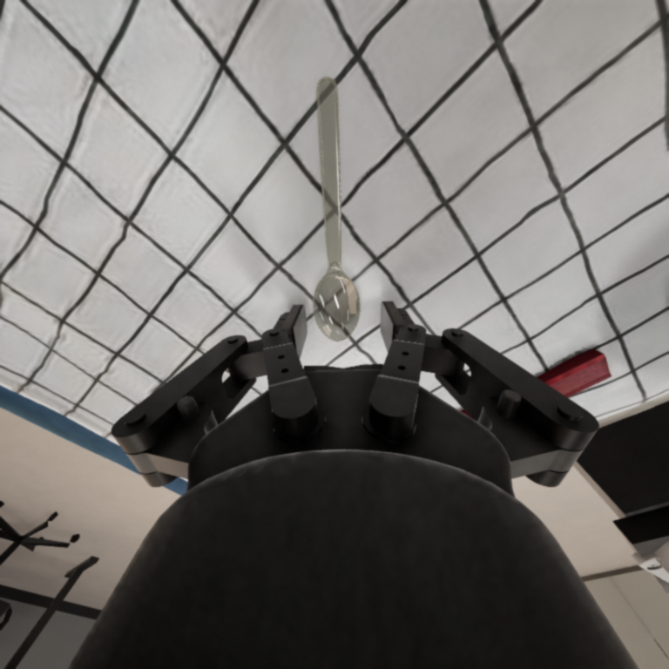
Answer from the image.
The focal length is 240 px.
distance camera the spoon seen at x=329, y=311
1) 6.4in
2) 12.2in
-> 1
distance camera pixel x=57, y=70
1) 2.8in
2) 4.3in
3) 6.7in
-> 2
distance camera pixel x=617, y=96
1) 2.7in
2) 1.1in
3) 1.7in
4) 4.2in
-> 4
